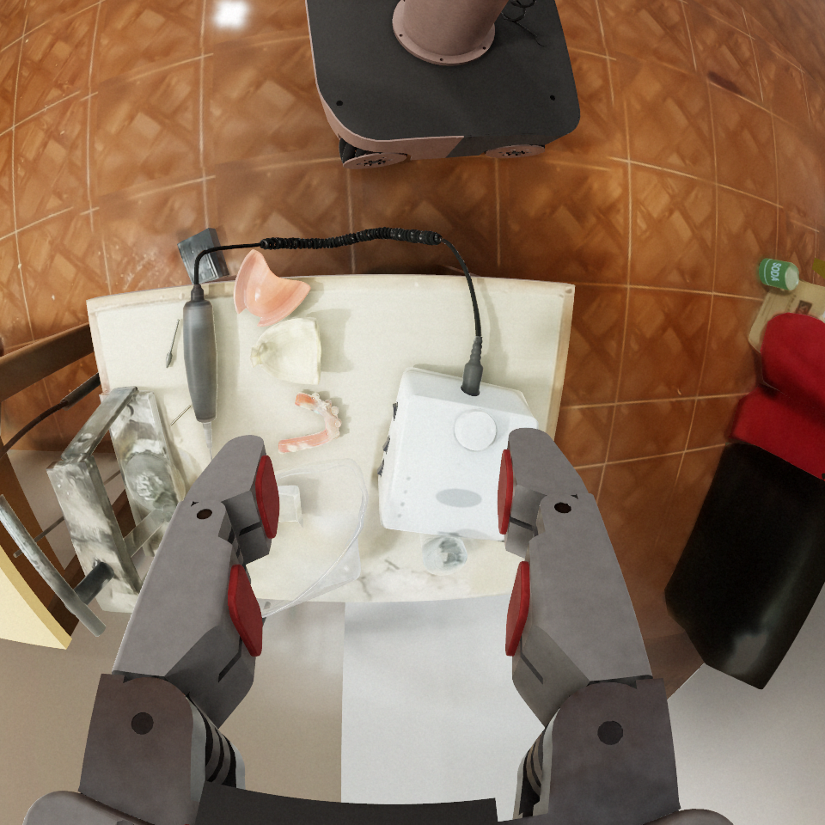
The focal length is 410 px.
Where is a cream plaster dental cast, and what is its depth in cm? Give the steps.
Location: (291, 362)
Opposite edges: (285, 321), (285, 380)
Size in the image = 380 - 321 = 59 px
Physical size ≈ 4.9 cm
Depth = focal length · physical size / size in the image = 410 · 4.9 / 59 = 34.1 cm
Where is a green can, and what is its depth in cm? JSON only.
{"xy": [772, 273], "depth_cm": 90.7}
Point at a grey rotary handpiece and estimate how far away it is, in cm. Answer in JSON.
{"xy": [197, 357], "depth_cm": 32.0}
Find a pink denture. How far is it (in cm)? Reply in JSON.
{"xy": [312, 443], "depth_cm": 37.6}
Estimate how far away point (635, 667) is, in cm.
7.2
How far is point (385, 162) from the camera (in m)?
0.80
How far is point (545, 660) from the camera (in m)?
0.09
